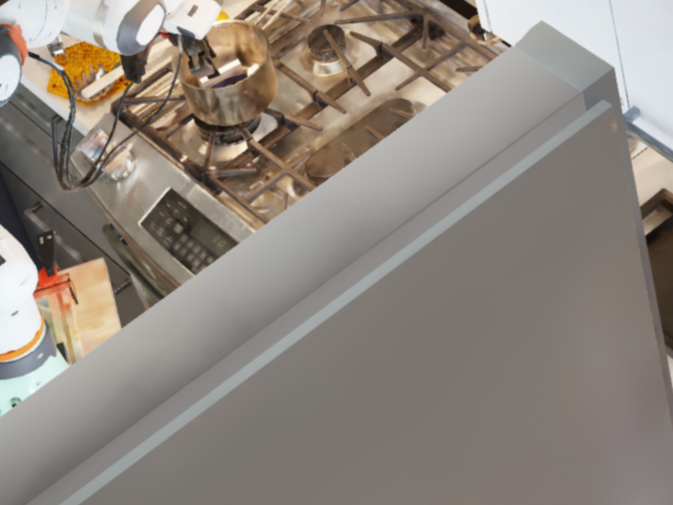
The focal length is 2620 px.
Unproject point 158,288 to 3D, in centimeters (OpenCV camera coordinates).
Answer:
(-30.9, 6.3, 455.8)

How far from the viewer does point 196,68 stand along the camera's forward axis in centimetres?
425.7

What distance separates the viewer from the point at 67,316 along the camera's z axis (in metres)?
4.337

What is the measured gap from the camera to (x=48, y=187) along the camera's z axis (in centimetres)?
524.0

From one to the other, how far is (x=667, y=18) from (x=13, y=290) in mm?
1087

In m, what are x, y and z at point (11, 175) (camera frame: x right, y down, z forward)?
(-0.670, -0.158, 5.421)

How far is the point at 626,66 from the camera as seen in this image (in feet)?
11.750

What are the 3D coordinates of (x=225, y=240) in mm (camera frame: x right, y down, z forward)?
(-185, -20, 4382)

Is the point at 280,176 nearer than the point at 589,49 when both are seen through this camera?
No

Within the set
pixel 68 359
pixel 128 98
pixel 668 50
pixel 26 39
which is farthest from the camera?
pixel 128 98

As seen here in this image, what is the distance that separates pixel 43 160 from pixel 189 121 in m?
0.659

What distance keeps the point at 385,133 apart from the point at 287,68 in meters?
0.230

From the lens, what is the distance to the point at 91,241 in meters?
5.218

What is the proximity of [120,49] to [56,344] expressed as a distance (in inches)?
20.16

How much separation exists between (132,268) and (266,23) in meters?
0.492

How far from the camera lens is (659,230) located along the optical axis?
418.1 centimetres

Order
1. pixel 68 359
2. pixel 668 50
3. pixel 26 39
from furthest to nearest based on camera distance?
pixel 68 359, pixel 26 39, pixel 668 50

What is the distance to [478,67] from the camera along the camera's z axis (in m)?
4.495

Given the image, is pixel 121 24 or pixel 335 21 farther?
pixel 335 21

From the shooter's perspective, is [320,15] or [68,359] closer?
[68,359]

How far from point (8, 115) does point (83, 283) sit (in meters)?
0.814

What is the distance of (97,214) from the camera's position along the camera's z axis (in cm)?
505.7

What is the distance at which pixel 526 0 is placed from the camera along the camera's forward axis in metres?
3.706
